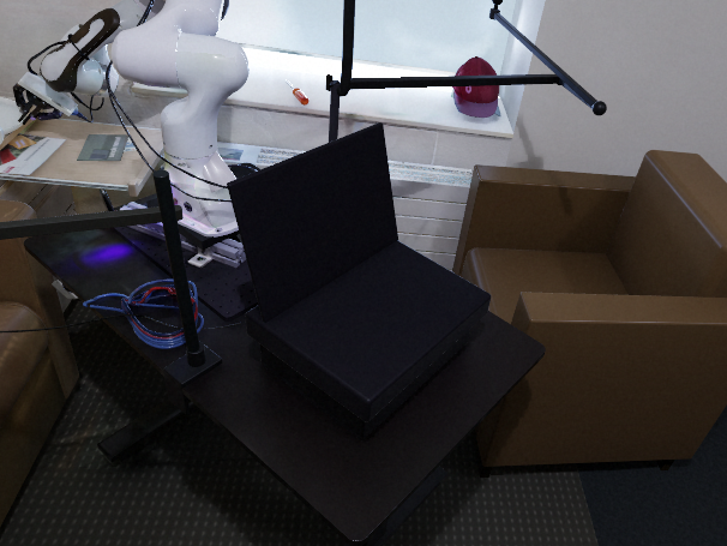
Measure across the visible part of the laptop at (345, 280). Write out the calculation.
Real span ≈ 48.1 cm
Endpoints: (272, 165), (415, 391)
Apparent span = sqrt((415 - 272)^2 + (391 - 165)^2) = 267 px
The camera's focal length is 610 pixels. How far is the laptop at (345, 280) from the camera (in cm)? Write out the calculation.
Depth = focal length * real span / apparent span = 610 * 48.1 / 267 = 109.9 cm
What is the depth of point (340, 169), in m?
1.15
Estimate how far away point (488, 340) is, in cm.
133.8
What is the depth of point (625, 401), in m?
1.73
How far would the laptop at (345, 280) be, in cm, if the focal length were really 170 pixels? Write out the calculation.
Depth = focal length * real span / apparent span = 170 * 48.1 / 267 = 30.6 cm
